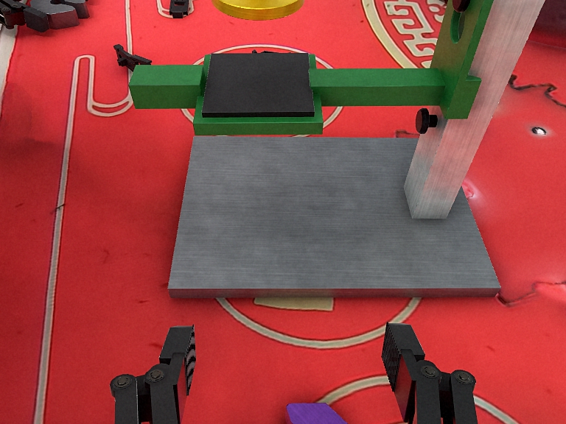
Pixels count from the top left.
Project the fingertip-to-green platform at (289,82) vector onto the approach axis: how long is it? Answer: 9.4 centimeters
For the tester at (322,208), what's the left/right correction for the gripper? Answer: 2.6 centimeters to the right
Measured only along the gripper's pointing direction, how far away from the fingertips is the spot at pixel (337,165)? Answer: 16.4 centimeters
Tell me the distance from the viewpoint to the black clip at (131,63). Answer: 39.5 centimeters
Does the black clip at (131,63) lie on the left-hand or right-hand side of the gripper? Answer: Left
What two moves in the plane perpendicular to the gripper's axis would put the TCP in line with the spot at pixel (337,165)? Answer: 4.0 centimeters to the right / 1.3 centimeters up
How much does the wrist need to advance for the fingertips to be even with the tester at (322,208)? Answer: 12.7 centimeters
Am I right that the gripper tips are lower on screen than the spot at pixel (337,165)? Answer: Yes
